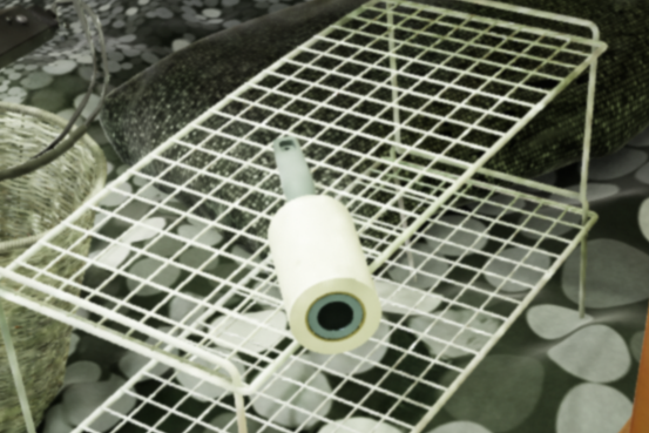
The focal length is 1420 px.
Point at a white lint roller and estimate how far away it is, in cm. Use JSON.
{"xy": [346, 298], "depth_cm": 91.2}
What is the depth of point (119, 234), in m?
1.683
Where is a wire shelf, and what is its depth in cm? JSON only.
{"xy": [36, 305], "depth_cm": 102.3}
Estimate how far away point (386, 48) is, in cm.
170.6
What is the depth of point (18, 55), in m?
1.206
